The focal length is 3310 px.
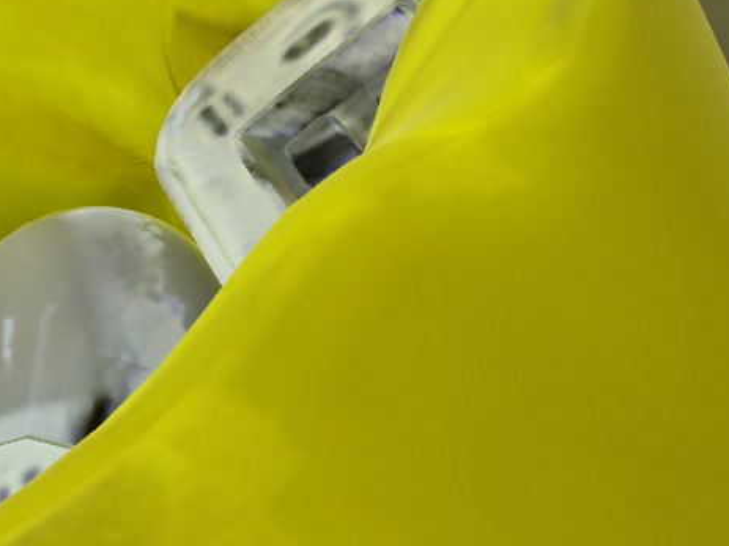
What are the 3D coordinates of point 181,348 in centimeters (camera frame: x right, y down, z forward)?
(-1.9, 0.8, 35.2)

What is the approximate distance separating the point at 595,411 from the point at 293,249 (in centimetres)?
4.3

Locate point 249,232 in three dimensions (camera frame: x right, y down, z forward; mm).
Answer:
(-16, -6, 473)

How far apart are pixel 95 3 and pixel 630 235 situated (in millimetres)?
165

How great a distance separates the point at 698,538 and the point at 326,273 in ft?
0.192

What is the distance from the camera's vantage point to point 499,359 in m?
0.371

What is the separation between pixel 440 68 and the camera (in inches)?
15.71

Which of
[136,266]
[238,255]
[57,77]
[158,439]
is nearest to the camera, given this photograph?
[158,439]

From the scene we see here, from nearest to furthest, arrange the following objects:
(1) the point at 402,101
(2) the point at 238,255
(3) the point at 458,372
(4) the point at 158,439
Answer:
(4) the point at 158,439 → (3) the point at 458,372 → (1) the point at 402,101 → (2) the point at 238,255

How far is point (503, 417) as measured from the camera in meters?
0.368

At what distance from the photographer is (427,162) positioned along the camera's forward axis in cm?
37.2

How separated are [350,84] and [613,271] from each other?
0.111 metres

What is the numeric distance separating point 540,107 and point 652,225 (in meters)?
0.020

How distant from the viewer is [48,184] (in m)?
0.553

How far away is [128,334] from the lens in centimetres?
49.9

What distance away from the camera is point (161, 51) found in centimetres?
52.8

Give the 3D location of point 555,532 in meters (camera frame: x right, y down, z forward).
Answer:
(0.021, 0.029, 0.367)

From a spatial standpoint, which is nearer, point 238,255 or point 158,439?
point 158,439

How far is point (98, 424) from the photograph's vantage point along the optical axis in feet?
1.627

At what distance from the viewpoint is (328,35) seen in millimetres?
492

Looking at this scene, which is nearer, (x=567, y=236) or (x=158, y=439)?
(x=158, y=439)

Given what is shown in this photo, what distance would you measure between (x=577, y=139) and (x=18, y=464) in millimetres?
112

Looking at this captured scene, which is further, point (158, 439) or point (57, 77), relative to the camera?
point (57, 77)
